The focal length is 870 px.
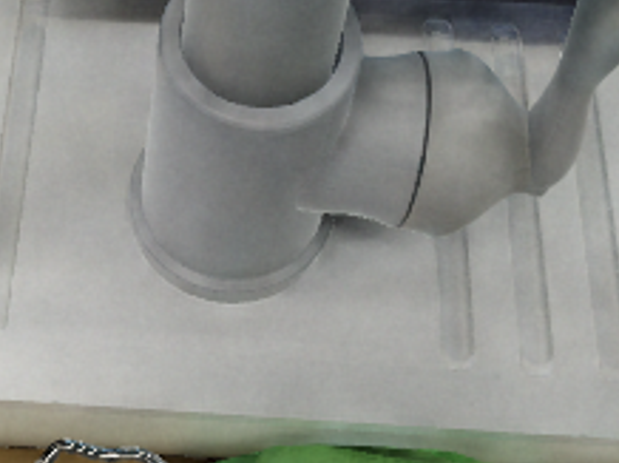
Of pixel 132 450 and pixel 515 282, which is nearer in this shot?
pixel 132 450

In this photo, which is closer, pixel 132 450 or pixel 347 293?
pixel 132 450

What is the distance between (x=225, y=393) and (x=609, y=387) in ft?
0.289

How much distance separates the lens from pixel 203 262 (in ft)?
0.630

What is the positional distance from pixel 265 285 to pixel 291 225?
2.5 cm

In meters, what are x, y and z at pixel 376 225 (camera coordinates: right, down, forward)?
(0.016, -0.001, 0.219)

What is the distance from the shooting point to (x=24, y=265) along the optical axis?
0.660 ft

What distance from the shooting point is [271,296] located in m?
0.208

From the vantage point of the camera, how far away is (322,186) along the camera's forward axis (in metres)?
0.165

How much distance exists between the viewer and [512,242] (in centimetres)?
22.5

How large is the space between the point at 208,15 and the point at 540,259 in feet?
0.414

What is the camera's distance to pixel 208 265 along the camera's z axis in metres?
0.193

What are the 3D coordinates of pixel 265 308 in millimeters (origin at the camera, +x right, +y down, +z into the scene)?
(-11, 18, 207)

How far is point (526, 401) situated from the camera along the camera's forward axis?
0.209 m

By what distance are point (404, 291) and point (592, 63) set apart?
87 millimetres

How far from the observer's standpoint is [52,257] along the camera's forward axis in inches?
8.00
